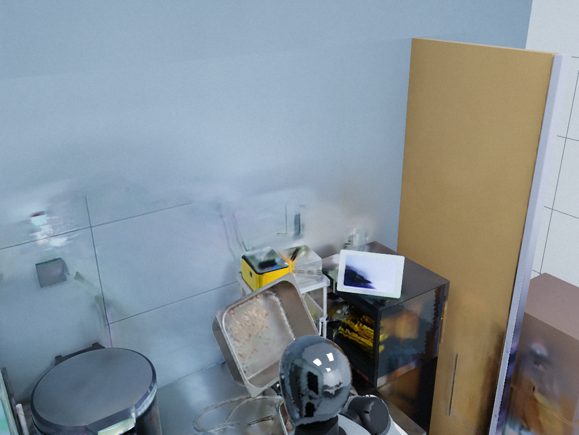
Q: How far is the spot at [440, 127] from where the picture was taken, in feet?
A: It's 8.0 feet away.
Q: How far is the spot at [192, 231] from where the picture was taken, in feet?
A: It's 7.1 feet away.
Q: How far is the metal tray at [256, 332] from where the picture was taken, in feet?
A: It's 5.7 feet away.
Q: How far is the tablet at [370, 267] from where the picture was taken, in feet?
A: It's 7.3 feet away.
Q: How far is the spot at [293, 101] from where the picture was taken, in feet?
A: It's 7.3 feet away.
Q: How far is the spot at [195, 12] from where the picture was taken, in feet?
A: It's 6.2 feet away.
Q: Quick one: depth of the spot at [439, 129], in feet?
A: 8.0 feet from the camera.
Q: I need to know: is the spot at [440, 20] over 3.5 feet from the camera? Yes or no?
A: Yes
